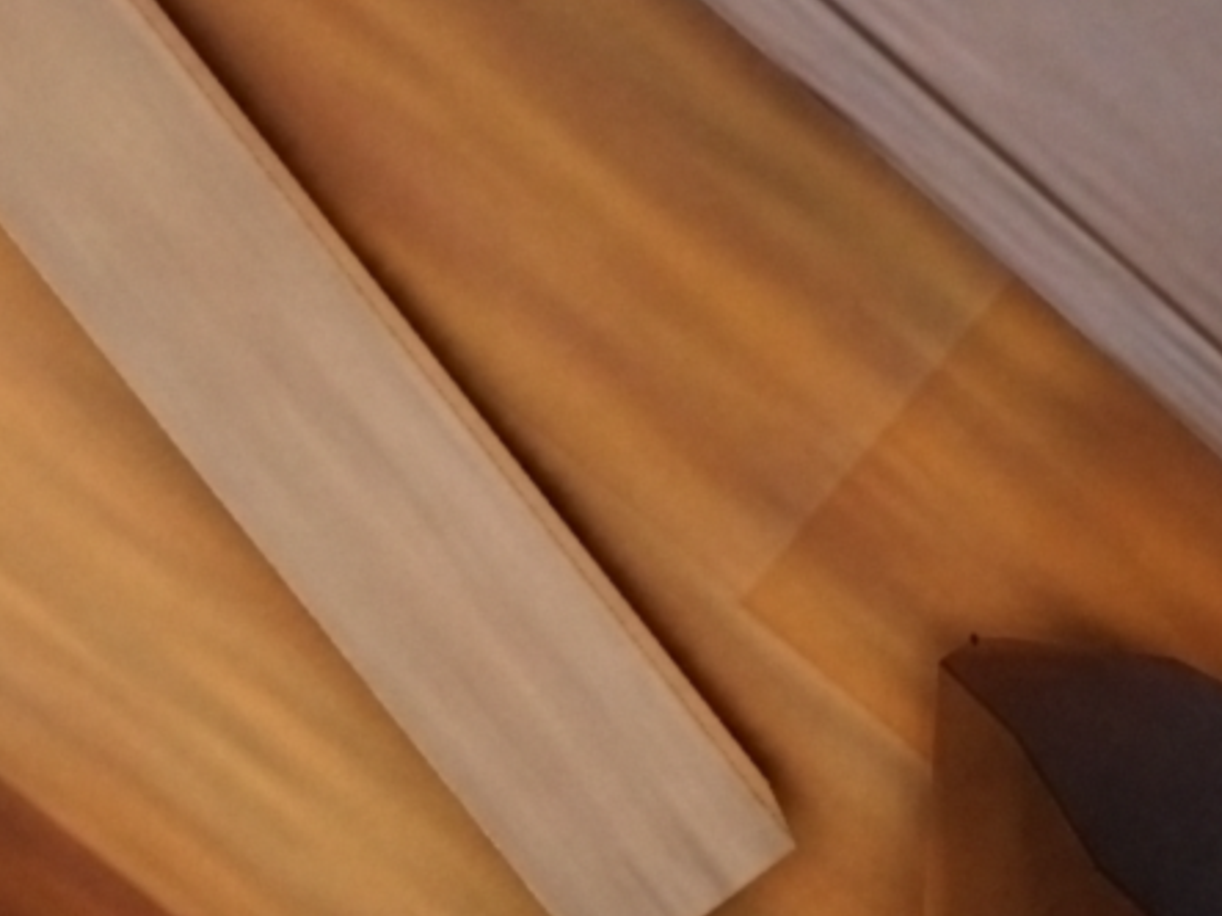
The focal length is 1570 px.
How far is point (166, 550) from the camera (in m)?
0.075
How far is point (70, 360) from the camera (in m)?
0.075
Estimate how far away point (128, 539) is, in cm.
7.5
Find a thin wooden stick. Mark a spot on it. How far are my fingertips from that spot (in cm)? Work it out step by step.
Where the fingertips would meet: pixel (349, 872), depth: about 7.1 cm
Thin wooden stick: pixel (470, 641), depth: about 6.5 cm
Forward = object depth - fingertip depth = 6.5 - 7.1 = -0.6 cm
Right of the fingertips: about 0.6 cm
Down from the fingertips: about -1.2 cm
Distance = sqrt(forward^2 + right^2 + down^2) = sqrt((-0.6)^2 + 0.6^2 + (-1.2)^2) = 1.5 cm
